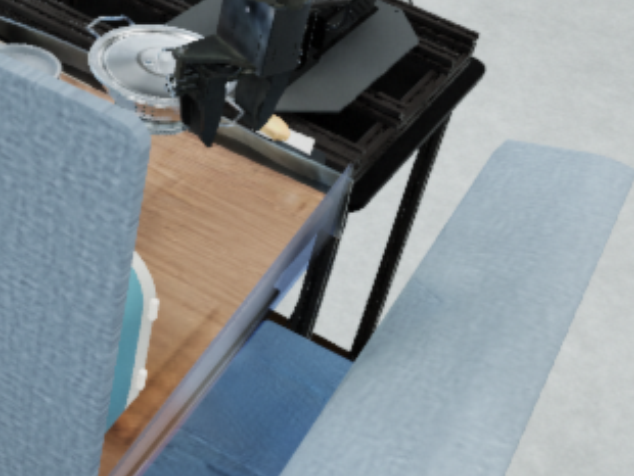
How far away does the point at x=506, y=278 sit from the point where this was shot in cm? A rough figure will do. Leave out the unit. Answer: 74
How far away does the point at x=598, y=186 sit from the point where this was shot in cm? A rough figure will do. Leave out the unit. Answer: 83
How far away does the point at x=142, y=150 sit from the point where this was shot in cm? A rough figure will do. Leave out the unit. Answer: 43
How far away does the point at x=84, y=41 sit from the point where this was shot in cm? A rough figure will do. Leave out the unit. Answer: 110
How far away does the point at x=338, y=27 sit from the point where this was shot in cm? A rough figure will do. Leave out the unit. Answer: 106
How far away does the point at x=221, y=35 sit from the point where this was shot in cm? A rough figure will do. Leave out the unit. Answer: 69
